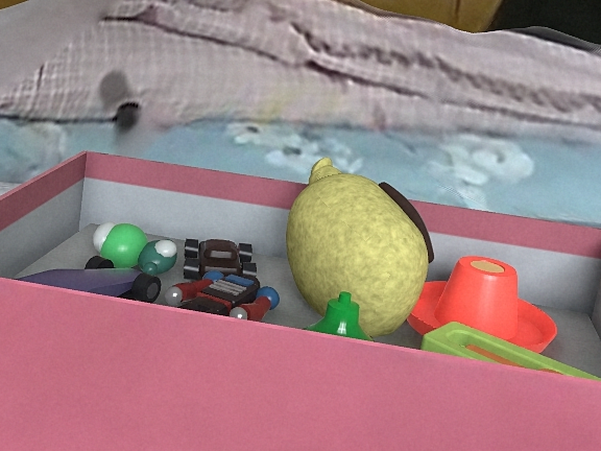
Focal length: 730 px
Seen from the camera, the surface at (391,264) lies at a depth of twenty-eight centimetres.
Depth comparison of the surface at (429,402) and the surface at (571,252): the farther is the surface at (571,252).
The estimated depth of the surface at (153,399) from the camera is twenty-two centimetres.
